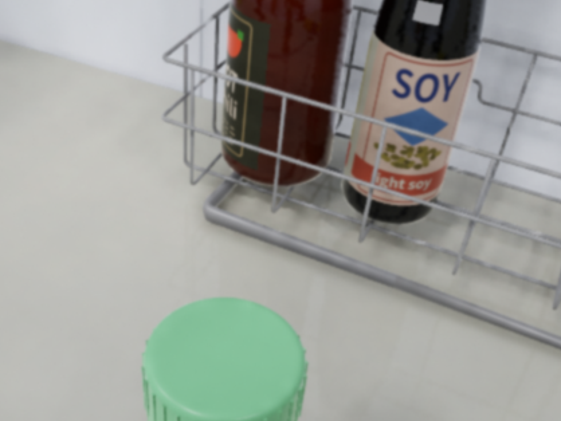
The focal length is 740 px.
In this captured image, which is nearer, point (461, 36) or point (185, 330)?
point (185, 330)

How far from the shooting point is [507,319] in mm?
338

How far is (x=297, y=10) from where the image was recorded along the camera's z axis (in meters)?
0.319

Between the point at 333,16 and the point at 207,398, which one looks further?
the point at 333,16

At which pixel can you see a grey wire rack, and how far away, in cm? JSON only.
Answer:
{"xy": [397, 282], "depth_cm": 35.2}

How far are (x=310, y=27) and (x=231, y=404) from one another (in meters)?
0.213

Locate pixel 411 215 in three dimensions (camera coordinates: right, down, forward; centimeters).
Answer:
(6.3, 0.2, 35.8)

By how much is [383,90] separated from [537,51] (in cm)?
9.9

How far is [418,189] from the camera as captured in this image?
34.8 cm

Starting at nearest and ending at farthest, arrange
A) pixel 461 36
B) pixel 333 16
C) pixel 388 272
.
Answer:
pixel 461 36 < pixel 333 16 < pixel 388 272

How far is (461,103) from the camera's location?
0.328 m

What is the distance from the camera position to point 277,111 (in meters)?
0.349

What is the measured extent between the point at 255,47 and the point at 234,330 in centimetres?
19.5

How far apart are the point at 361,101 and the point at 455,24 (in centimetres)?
5.7

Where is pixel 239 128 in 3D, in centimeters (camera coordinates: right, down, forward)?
(-2.0, -4.0, 36.3)

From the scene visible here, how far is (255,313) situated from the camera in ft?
0.556

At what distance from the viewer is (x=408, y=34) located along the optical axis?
0.304 meters

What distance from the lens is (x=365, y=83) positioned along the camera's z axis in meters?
0.333
